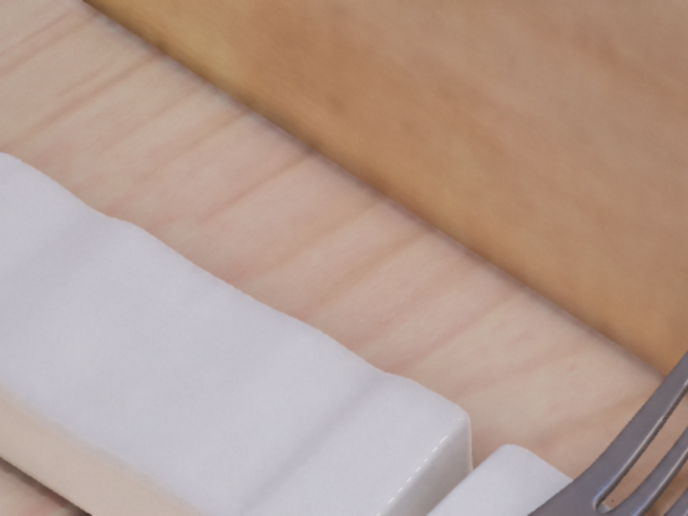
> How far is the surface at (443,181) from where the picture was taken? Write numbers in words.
Five hundred eighty-two millimetres
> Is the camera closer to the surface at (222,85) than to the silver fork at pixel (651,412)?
No
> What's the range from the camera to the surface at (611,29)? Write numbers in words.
Five hundred twenty-nine millimetres
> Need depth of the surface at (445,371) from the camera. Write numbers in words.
Five hundred sixty-four millimetres
